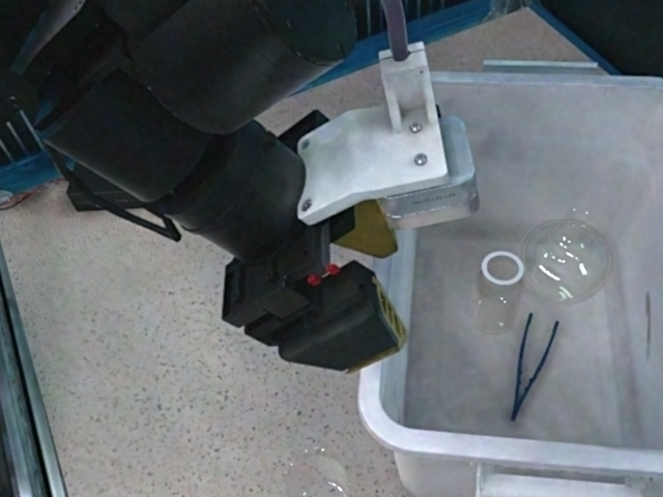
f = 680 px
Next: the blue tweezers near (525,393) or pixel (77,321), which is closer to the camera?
The blue tweezers near (525,393).
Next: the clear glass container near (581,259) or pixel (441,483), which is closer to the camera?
Pixel (441,483).
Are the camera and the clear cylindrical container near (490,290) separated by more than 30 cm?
Yes.
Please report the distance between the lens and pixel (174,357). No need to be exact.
Roughly 62 cm.
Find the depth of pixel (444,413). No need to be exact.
Roughly 56 cm.
